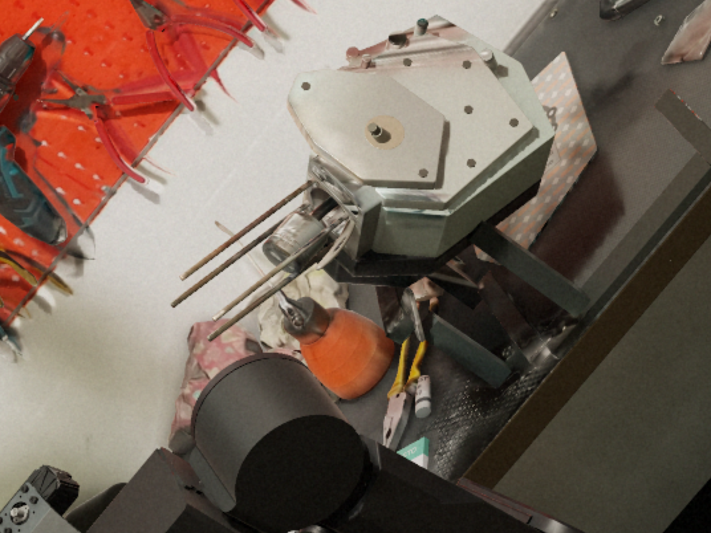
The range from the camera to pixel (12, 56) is 3.6 m.
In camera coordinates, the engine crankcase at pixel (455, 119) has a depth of 3.3 m.
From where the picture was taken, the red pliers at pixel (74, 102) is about 3.6 m away.
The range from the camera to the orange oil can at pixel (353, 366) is 3.6 m.
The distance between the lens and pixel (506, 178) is 3.3 m.
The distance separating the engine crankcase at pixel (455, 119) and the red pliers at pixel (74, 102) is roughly 0.6 m.
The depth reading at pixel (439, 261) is 3.3 m.
